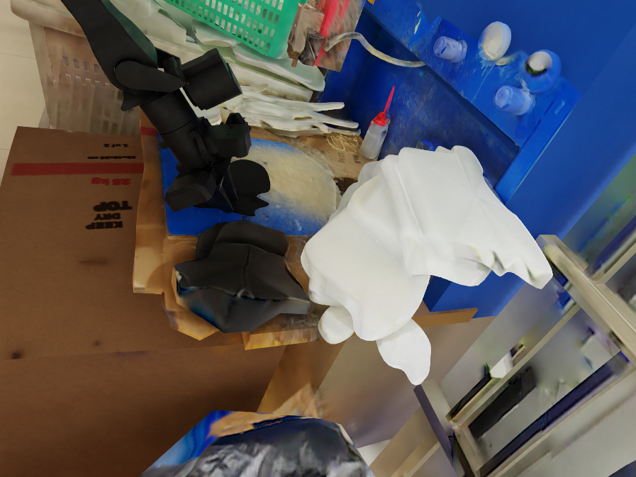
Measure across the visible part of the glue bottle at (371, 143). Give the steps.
Physical size ≈ 9.2 cm
Opposite edges: (366, 157), (381, 122)
Apparent size = √((381 - 366)² + (157 - 122)²) = 38 px
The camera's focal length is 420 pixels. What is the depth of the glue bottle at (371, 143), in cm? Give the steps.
Distance = focal length × physical size / apparent size = 420 × 9.2 / 38 = 101.7 cm
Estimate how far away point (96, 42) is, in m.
0.47
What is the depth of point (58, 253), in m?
0.62
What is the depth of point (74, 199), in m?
0.71
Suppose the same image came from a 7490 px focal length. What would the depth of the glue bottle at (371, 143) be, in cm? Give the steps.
Distance = focal length × physical size / apparent size = 7490 × 9.2 / 38 = 1813.4 cm
